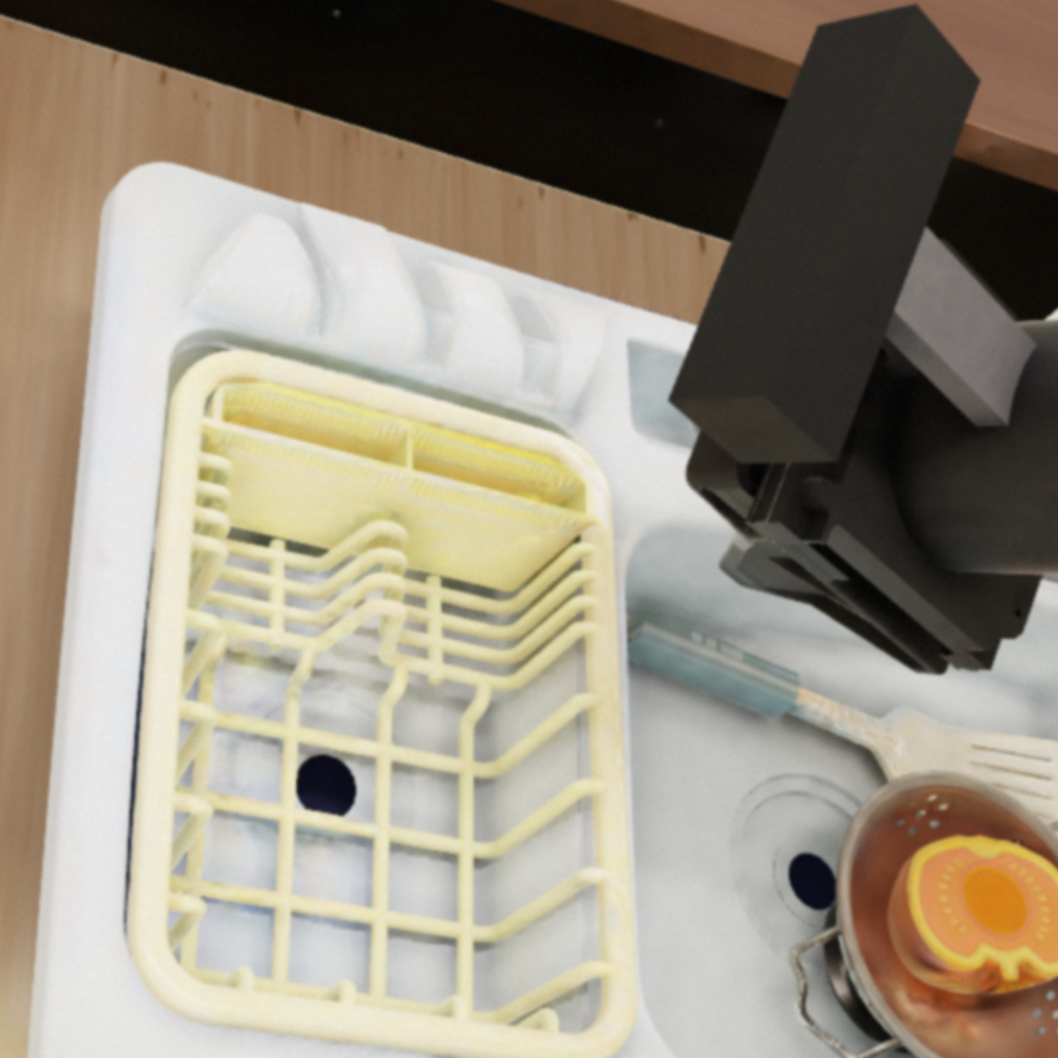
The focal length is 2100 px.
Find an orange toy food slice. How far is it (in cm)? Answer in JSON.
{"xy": [954, 931], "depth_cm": 62.3}
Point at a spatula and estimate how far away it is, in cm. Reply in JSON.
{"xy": [908, 736], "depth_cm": 69.3}
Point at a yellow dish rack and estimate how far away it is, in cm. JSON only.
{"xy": [511, 503], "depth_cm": 58.4}
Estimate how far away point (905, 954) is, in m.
0.63
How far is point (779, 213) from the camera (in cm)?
41.8
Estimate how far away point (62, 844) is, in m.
0.49
